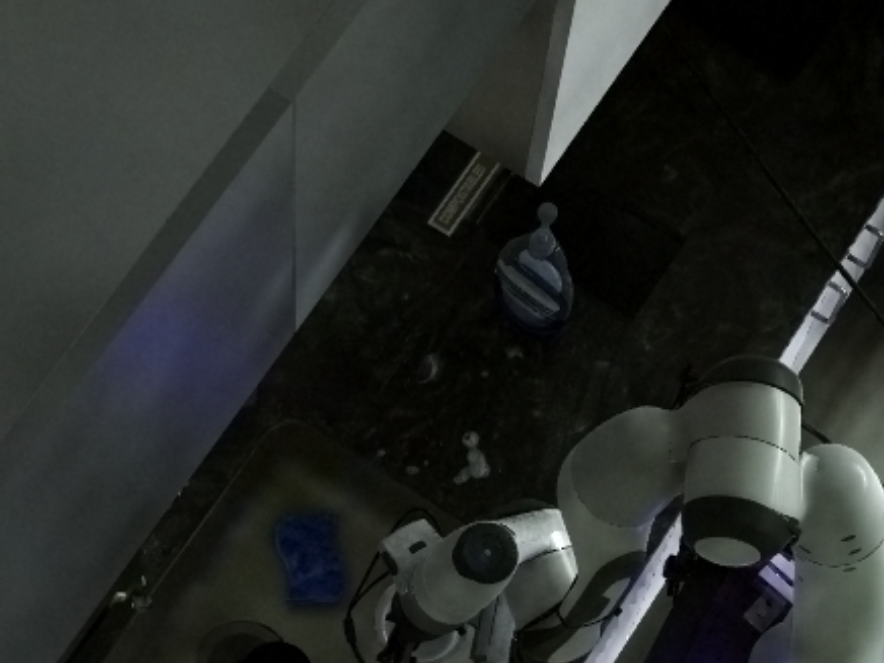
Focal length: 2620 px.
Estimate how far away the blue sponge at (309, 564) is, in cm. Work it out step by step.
Real size ≈ 11.1 cm
Endpoints: (307, 515), (312, 602)
Size in the image = √((312 − 307)² + (602 − 515)²) = 87 px
Depth = focal length × real size ÷ size in the image = 2620 × 11.1 ÷ 87 = 334.3 cm
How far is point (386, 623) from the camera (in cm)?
325.7
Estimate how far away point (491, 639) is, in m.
3.003
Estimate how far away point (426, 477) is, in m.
3.183
